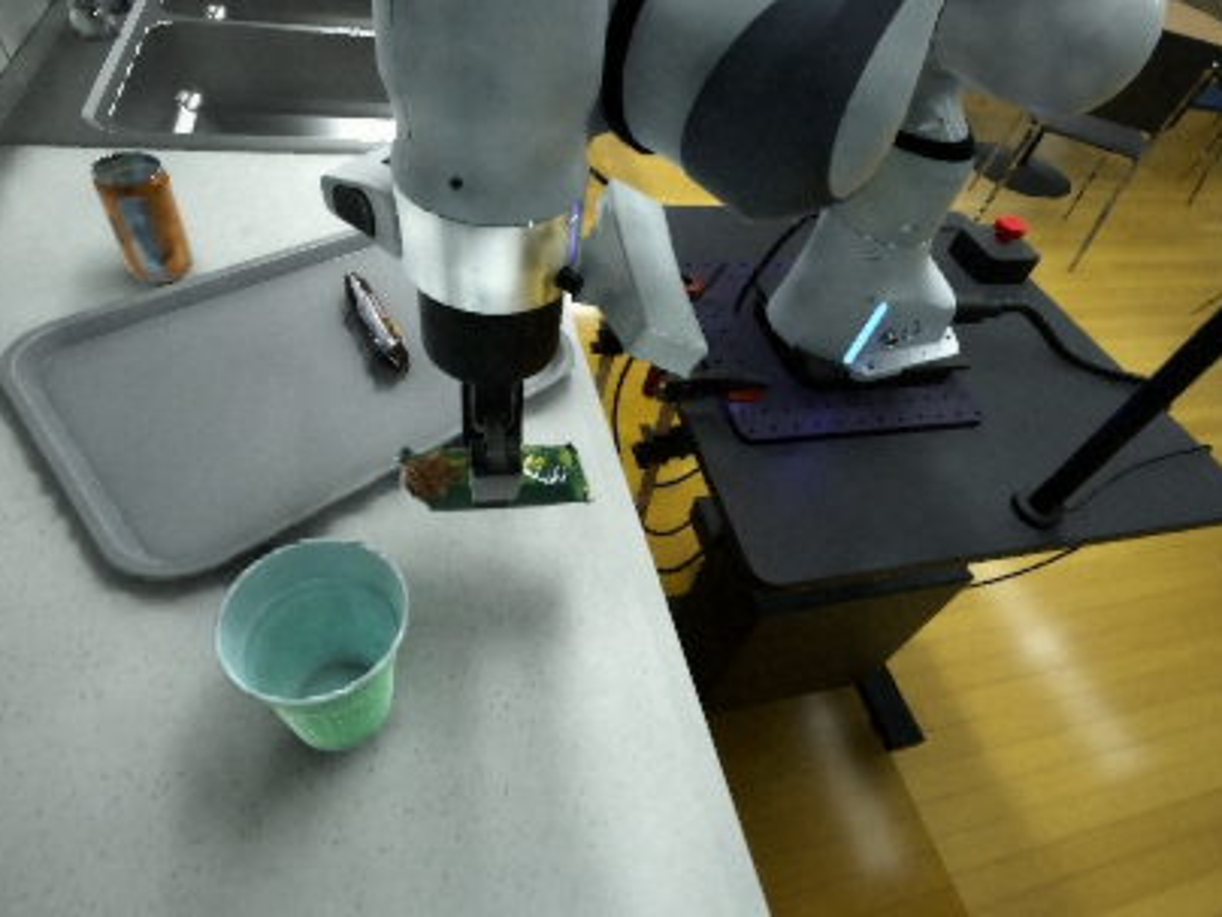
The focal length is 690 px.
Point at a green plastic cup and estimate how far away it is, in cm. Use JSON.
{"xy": [313, 627], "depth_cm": 42.3}
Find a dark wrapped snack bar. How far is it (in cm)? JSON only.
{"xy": [379, 346], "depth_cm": 62.2}
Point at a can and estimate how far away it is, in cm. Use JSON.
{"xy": [149, 189], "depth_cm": 60.7}
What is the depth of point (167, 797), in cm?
39.2
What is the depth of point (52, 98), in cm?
85.0
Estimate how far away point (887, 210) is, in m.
0.636
